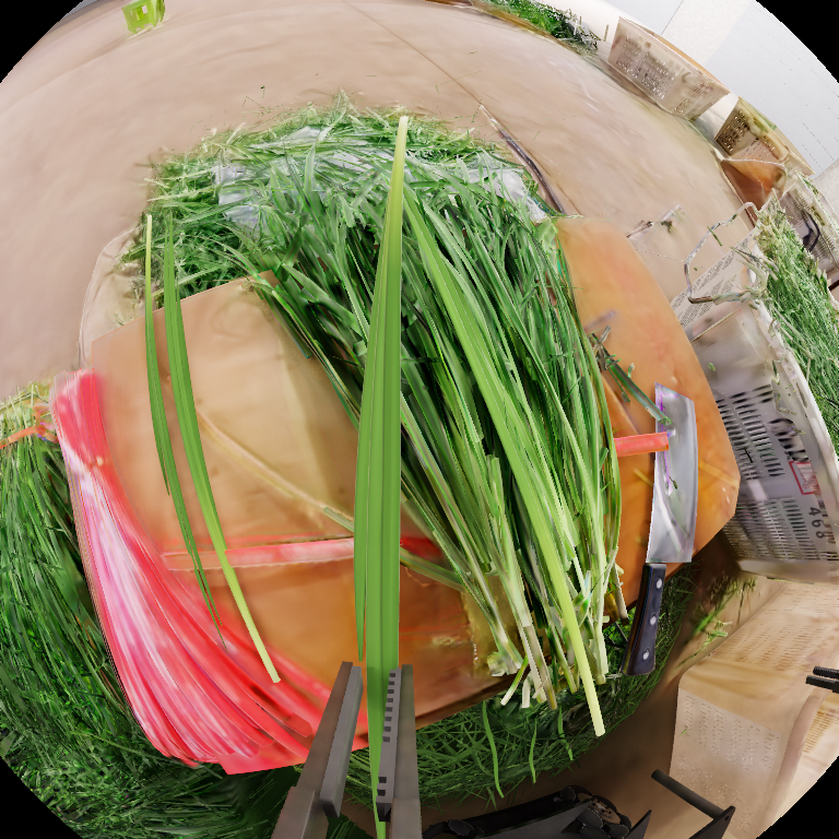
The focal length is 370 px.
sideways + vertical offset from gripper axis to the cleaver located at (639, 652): Right by 19.5 cm / down by 11.0 cm.
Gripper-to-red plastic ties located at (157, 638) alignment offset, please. Left by 16.6 cm / down by 6.7 cm.
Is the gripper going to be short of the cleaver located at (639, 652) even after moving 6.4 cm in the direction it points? Yes.
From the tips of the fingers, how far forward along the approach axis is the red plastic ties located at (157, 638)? 7.2 cm.
